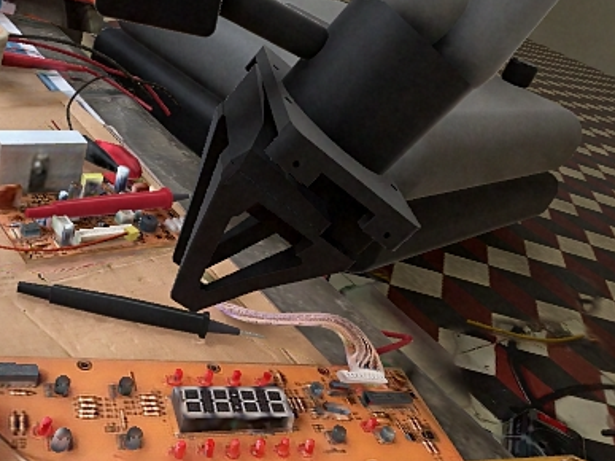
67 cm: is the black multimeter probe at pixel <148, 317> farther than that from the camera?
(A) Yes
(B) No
(B) No
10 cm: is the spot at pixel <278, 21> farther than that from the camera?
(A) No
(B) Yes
(B) Yes
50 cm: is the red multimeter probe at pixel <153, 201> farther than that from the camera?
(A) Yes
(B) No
(B) No
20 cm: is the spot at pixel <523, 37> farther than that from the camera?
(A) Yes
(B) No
(A) Yes
